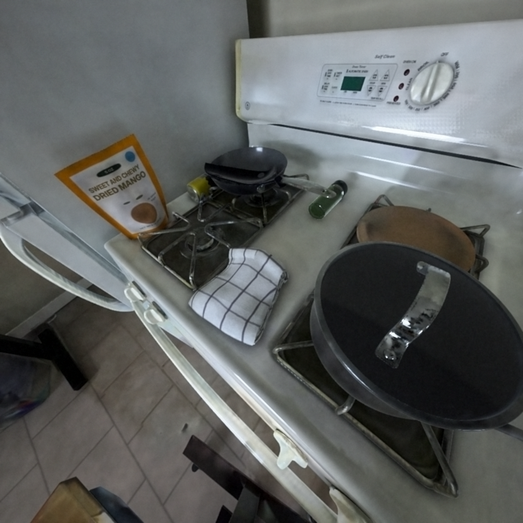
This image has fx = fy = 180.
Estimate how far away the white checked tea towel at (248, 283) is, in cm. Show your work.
Physical span: about 14.8 cm
Edge pixels: (218, 328), (270, 253)
Span in the image = sqrt((270 - 218)^2 + (328 - 253)^2) = 91 px
Distance = focal length * physical span / span in the image = 180 * 14.8 / 91 = 29.3 cm
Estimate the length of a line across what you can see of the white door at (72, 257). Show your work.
Physical span: about 13.1 cm
Edge pixels: (52, 282), (85, 242)
Span in the image = sqrt((85 - 52)^2 + (282 - 242)^2) = 52 px
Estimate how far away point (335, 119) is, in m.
0.424
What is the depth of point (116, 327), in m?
1.286
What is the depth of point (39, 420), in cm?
100.3
